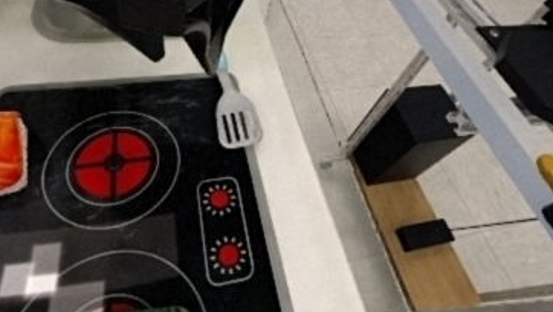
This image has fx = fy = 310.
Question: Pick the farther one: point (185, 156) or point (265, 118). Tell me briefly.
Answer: When point (185, 156) and point (265, 118) are compared by camera distance, the farther is point (265, 118).

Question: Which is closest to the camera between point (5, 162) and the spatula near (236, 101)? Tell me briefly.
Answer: Of point (5, 162) and the spatula near (236, 101), the lower depth value goes to point (5, 162).

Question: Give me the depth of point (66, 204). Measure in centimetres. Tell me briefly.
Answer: From the lens, point (66, 204) is about 19.2 centimeters away.

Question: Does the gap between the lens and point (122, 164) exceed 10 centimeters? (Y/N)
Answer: Y

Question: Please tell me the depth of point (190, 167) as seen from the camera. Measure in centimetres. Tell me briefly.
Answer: Looking through the camera, point (190, 167) is about 22.2 centimeters away.

